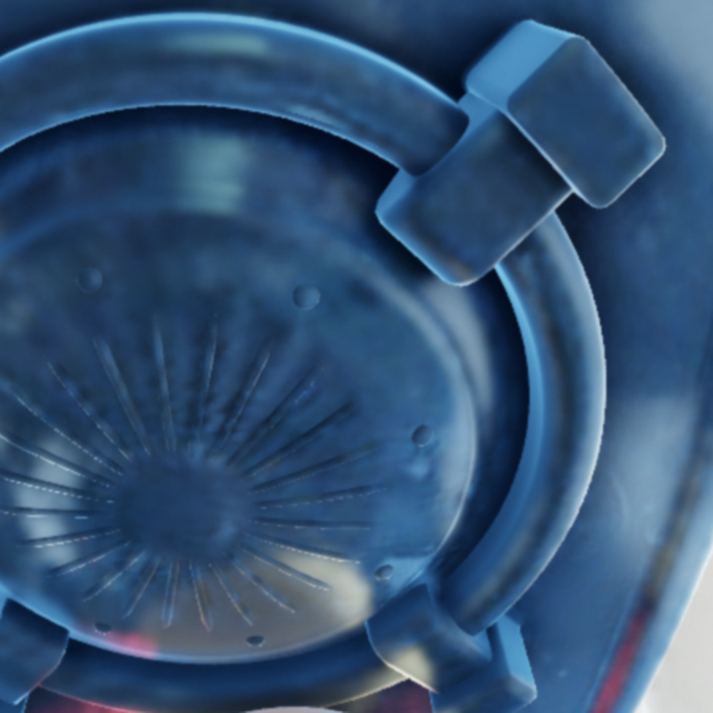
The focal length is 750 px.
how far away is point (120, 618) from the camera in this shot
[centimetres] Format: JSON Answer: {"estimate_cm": 6.4}
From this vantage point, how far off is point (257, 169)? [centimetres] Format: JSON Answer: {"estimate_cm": 5.0}
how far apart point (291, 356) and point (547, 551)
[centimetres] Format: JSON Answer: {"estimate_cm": 3.2}
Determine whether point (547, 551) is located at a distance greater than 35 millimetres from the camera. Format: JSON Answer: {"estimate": true}
